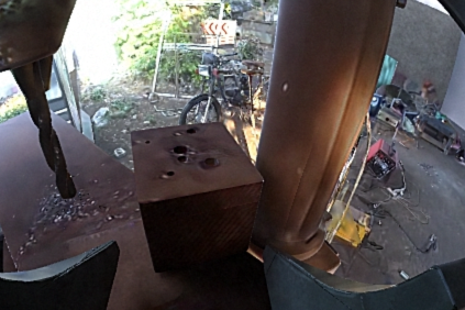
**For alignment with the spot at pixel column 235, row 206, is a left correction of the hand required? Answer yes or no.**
no

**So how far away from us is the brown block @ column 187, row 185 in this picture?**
Looking through the camera, the brown block @ column 187, row 185 is about 12.5 cm away.

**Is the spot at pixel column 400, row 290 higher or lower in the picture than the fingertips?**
The spot at pixel column 400, row 290 is lower in the picture.

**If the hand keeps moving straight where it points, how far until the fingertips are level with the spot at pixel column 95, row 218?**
The spot at pixel column 95, row 218 lies ahead of the gripper tips, along the gripper axis, by 3.7 cm.

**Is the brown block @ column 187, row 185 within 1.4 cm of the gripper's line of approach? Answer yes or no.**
no

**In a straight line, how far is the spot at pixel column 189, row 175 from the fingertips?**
From the end effector fingertips to the spot at pixel column 189, row 175 it is 3.7 cm.

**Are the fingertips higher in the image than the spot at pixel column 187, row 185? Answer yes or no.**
No.

